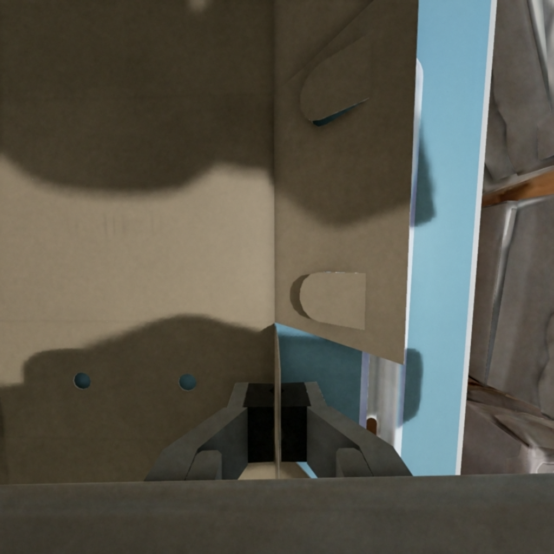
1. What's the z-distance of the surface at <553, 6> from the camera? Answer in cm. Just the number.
15.8
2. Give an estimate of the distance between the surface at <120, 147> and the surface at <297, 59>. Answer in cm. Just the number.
9.6
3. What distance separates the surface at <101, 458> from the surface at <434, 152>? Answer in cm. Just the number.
24.4
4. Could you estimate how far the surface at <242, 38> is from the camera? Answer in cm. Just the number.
10.3
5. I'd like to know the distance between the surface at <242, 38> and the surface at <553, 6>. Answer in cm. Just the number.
24.5
